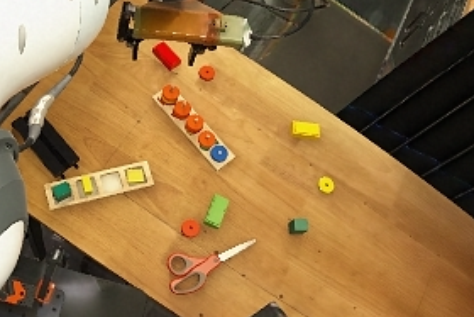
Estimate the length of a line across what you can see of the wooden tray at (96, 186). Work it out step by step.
Real size: about 21.2 cm
Edge pixels: (47, 198), (150, 173)
Size in the image = sqrt((150 - 47)^2 + (198 - 173)^2) = 106 px
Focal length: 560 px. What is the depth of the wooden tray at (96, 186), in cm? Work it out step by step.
Distance = focal length * real size / size in the image = 560 * 21.2 / 106 = 112.0 cm
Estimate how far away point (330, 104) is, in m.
2.353
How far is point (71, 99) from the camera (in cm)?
115.2
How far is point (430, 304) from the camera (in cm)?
120.5
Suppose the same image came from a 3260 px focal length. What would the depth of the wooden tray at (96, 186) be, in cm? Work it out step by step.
Distance = focal length * real size / size in the image = 3260 * 21.2 / 106 = 652.0 cm
